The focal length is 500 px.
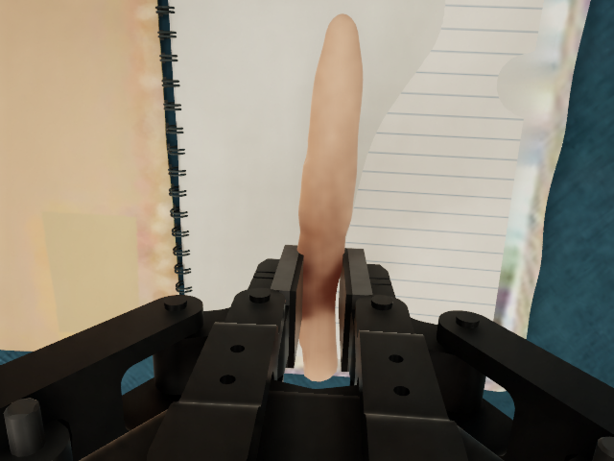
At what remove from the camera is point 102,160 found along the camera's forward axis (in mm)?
206

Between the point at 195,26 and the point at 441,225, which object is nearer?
the point at 195,26

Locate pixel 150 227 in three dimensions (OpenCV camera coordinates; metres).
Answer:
(-0.067, -0.001, 0.215)

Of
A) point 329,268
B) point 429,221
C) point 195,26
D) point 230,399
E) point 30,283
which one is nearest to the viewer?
point 230,399

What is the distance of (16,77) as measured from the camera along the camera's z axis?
0.642 feet

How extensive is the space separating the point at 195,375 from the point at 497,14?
16.4cm

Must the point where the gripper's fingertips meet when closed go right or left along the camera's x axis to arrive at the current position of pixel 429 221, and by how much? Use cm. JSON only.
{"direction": "right", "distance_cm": 4.5}

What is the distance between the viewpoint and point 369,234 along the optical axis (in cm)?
20.7

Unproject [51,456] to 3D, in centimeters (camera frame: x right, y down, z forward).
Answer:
(-4.0, 3.5, 7.8)

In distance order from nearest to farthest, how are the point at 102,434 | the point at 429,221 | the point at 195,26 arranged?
the point at 102,434 < the point at 195,26 < the point at 429,221

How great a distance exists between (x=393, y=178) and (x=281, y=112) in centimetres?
5.1

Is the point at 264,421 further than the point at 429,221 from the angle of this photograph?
No

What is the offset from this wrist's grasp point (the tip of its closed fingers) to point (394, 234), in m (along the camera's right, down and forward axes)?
(0.032, -0.015, 0.052)

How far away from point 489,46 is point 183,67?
113mm

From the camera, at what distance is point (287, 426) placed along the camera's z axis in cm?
7.7

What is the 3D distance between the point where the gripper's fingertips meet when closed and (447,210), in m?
0.074

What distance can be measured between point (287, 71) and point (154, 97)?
2.12 inches

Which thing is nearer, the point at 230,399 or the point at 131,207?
the point at 230,399

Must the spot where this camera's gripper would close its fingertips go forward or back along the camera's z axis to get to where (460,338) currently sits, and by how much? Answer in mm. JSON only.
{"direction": "back", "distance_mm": 52}

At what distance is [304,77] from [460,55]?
58 millimetres

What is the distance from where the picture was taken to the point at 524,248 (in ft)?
0.673

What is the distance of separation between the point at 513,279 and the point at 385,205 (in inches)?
2.49

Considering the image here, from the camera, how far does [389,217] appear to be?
0.204 meters

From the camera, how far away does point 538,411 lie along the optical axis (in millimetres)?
88

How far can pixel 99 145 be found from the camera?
0.668 ft

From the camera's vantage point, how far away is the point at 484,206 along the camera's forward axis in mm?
201

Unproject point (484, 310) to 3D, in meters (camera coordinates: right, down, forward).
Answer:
(0.076, 0.034, 0.214)
